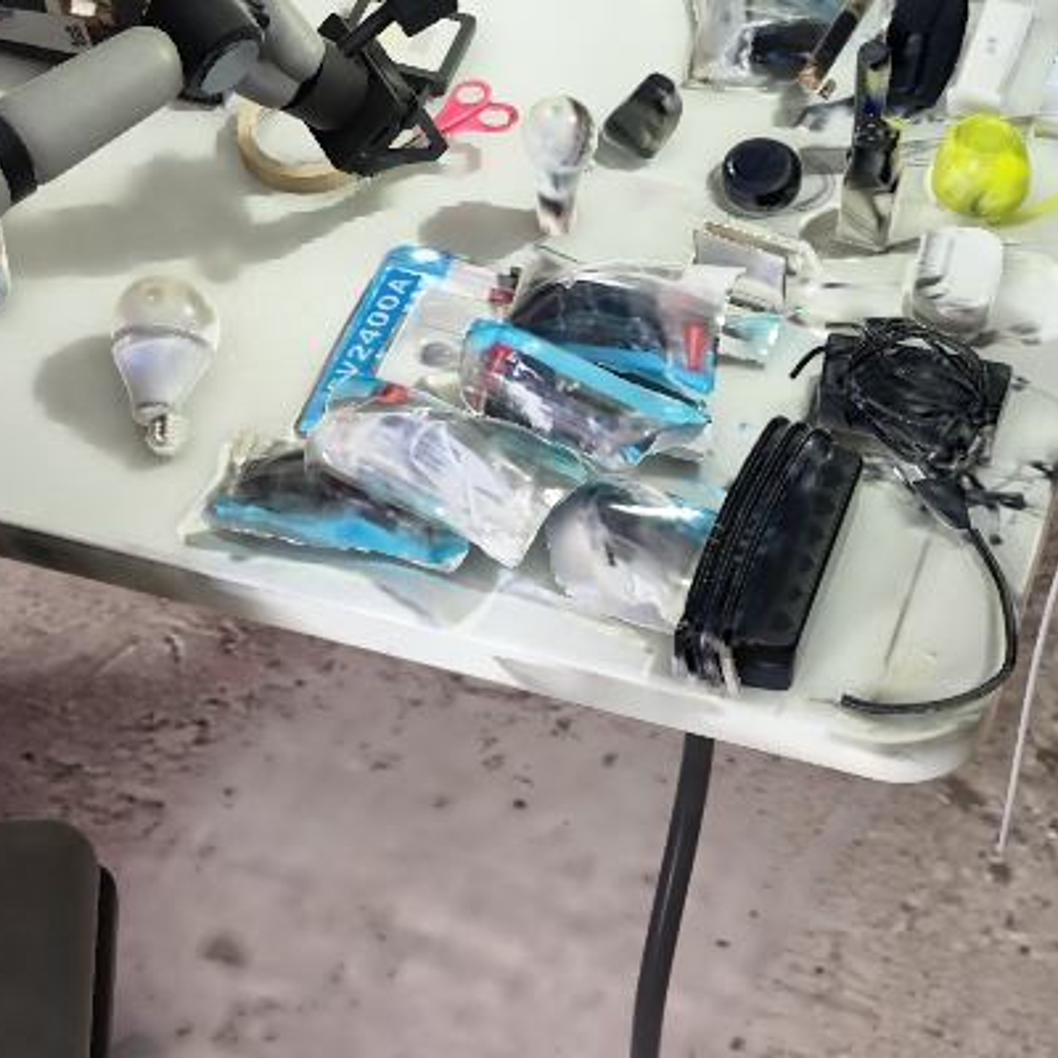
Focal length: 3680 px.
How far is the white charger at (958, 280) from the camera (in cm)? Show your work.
Real size: about 5.6 cm
Edge pixels: (915, 273), (996, 287)
Apparent size = sqrt((996 - 915)^2 + (287 - 273)^2) = 82 px
Distance from the camera = focal length * real size / apparent size = 3680 * 5.6 / 82 = 251.3 cm
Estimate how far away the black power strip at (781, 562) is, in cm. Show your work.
Real size: about 8.3 cm
Edge pixels: (709, 536), (830, 581)
Apparent size = sqrt((830 - 709)^2 + (581 - 536)^2) = 129 px
Distance from the camera = focal length * real size / apparent size = 3680 * 8.3 / 129 = 236.8 cm
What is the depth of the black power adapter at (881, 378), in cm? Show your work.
Real size: about 13.5 cm
Edge pixels: (815, 349), (999, 430)
Apparent size = sqrt((999 - 815)^2 + (430 - 349)^2) = 201 px
Distance from the camera = focal length * real size / apparent size = 3680 * 13.5 / 201 = 247.2 cm
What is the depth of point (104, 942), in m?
2.936
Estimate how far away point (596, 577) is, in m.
2.369
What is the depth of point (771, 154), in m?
2.596
